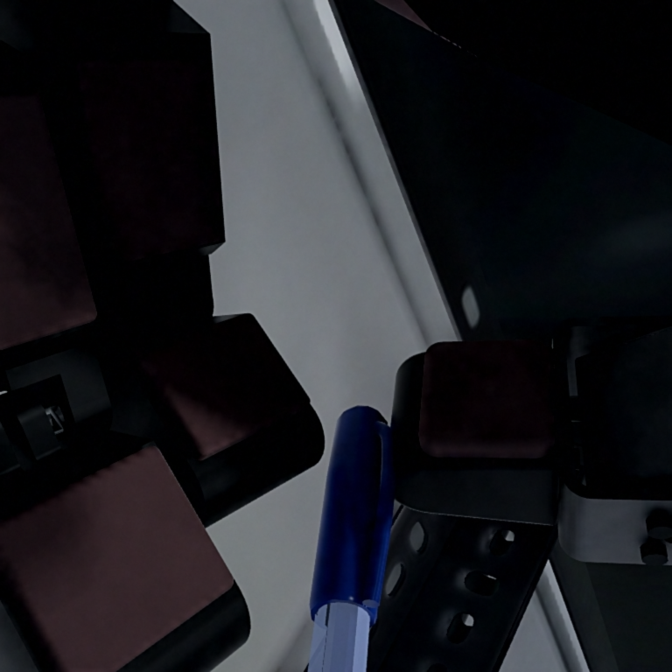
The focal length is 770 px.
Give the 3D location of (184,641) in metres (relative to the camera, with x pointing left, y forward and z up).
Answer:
(0.018, 0.092, -0.036)

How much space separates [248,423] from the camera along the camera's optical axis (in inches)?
4.53

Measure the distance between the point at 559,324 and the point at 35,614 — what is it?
0.092m

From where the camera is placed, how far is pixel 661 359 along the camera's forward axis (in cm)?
12.2

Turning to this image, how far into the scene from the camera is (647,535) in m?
0.115

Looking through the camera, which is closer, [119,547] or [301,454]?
[119,547]

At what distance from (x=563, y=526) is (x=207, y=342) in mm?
62

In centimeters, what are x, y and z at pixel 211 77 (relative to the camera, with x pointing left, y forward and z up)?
(2.0, 12.3, 4.1)

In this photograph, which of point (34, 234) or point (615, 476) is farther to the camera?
point (615, 476)

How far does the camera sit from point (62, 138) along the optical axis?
106 mm

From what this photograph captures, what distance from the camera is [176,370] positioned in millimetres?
113

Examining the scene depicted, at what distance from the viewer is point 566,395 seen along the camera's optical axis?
0.401 feet

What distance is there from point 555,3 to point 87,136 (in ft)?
0.297

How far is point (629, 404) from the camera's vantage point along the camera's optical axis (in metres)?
0.120

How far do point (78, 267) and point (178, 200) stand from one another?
27mm

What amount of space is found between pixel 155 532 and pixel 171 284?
0.054m

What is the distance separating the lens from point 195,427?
0.110 meters

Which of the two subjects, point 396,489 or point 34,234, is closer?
point 34,234

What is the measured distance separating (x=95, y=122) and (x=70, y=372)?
0.035 metres

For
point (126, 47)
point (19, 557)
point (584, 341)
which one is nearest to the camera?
point (19, 557)

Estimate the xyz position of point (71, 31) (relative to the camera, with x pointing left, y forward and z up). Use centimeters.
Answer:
(3.6, 10.4, 4.1)

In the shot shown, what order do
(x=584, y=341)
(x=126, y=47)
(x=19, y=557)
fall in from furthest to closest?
(x=584, y=341) > (x=126, y=47) > (x=19, y=557)

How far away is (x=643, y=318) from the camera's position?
0.427 feet
